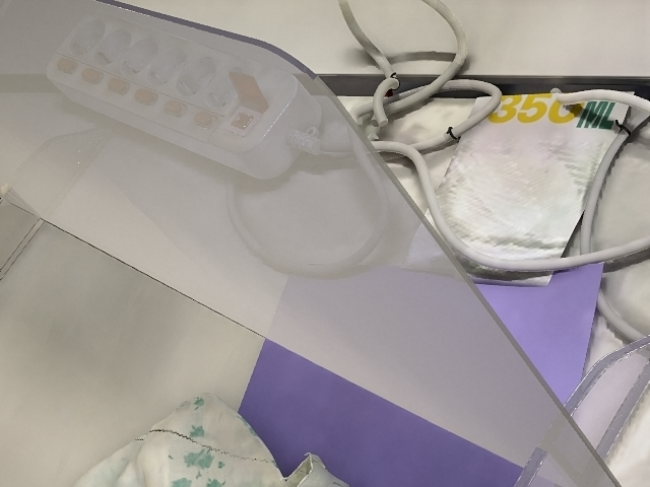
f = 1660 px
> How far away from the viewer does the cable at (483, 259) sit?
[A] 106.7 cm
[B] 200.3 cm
[A]
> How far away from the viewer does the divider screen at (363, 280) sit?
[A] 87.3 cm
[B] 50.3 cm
[A]
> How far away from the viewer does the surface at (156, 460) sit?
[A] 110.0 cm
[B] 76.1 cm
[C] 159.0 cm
[A]
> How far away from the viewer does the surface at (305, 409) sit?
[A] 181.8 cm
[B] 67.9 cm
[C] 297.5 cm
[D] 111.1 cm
[D]
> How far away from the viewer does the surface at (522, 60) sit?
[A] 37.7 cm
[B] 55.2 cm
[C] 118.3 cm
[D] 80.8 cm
[C]
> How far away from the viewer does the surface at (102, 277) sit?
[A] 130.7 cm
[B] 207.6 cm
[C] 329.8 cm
[A]
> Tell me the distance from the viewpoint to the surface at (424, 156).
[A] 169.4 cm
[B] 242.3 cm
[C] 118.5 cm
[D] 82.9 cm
[C]
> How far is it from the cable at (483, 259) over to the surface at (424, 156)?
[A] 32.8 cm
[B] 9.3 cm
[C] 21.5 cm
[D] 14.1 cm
[D]
